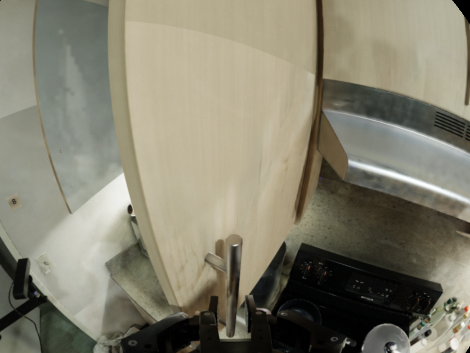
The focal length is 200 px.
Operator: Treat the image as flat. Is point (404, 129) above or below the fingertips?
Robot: above
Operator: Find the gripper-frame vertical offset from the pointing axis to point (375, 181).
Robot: 127 mm up
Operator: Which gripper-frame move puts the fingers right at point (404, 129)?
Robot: 340 mm right / 233 mm up / 70 mm forward
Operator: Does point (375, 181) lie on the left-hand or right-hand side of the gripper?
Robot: right
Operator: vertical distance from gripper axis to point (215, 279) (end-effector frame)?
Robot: 19 mm up
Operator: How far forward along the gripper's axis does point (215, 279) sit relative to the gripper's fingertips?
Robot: 22 mm
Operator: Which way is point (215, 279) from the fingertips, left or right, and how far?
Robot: 17 mm left
